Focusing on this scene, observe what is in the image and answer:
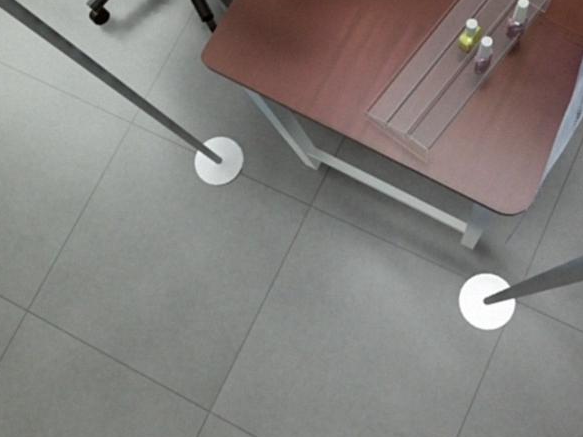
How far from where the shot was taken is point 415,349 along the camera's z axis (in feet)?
5.414

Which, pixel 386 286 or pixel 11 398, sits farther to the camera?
pixel 11 398

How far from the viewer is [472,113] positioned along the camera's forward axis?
971 mm

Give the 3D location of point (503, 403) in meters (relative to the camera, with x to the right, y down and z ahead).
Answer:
(0.532, 0.463, 1.584)

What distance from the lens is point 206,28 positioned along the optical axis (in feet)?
6.316

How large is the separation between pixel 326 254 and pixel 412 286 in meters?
0.247

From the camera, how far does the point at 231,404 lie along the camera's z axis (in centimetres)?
173.3

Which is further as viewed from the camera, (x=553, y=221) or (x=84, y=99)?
(x=84, y=99)

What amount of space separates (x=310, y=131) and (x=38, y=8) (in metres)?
0.978

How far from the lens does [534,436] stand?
5.107ft

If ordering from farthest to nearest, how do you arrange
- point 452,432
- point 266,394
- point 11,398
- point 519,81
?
1. point 11,398
2. point 266,394
3. point 452,432
4. point 519,81

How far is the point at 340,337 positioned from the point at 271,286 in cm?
23.2

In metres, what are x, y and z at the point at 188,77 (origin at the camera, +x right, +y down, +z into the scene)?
(-0.303, -0.421, 1.911)

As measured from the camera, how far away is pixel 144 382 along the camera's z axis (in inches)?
70.61

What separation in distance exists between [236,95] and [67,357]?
2.825 feet

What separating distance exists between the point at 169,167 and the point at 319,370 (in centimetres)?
71.3

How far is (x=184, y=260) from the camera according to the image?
5.983ft

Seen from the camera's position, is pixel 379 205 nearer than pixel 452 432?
No

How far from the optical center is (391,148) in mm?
991

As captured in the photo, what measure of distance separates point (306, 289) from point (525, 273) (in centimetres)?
58.0

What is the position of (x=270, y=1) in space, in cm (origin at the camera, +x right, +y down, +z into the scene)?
(-3.5, -37.2, 107.6)

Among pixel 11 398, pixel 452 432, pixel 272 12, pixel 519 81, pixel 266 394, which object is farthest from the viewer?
pixel 11 398

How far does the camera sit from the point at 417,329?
1.657m
